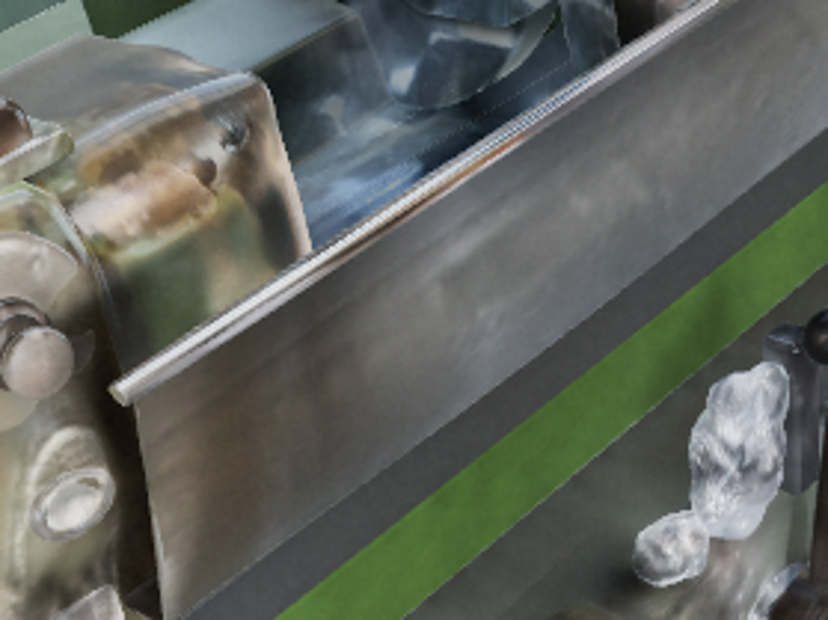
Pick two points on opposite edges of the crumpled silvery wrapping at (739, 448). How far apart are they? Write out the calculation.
Physical span: about 14.4 cm
Endpoints: (675, 581), (781, 364)
Apparent span = sqrt((781 - 675)^2 + (581 - 364)^2) = 242 px
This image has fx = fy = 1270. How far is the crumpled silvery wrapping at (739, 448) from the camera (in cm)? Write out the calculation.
Depth = focal length * physical span / apparent span = 1270 * 14.4 / 242 = 75.6 cm
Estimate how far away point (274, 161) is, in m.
0.60
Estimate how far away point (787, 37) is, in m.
0.69
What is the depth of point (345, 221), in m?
0.92
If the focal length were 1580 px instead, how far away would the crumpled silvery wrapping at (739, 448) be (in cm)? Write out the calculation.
Depth = focal length * physical span / apparent span = 1580 * 14.4 / 242 = 94.0 cm
